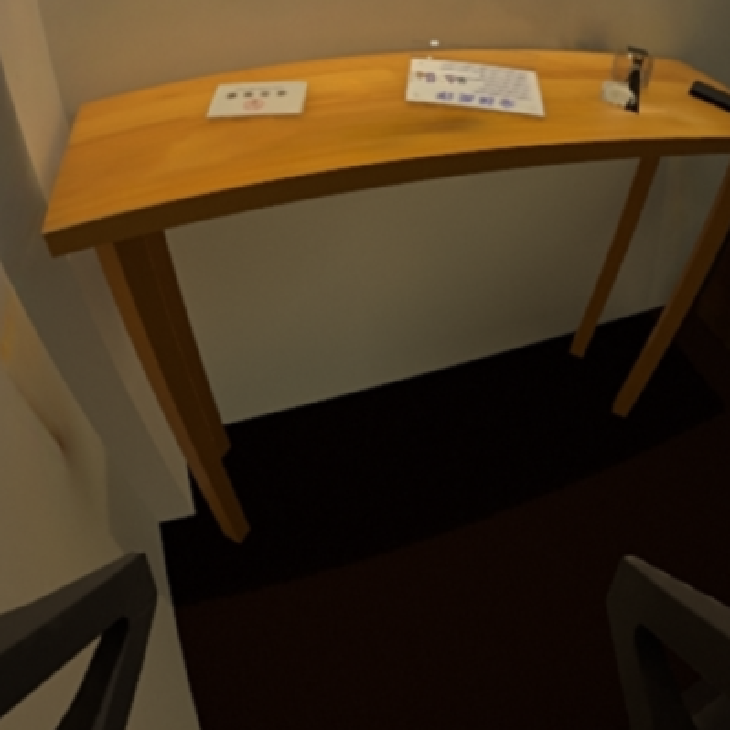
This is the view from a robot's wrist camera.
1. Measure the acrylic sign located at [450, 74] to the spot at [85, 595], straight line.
Somewhere around 612 millimetres.
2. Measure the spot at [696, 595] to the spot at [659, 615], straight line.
Somewhere around 8 millimetres.
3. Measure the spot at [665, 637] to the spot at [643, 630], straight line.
Somewhere around 12 millimetres.
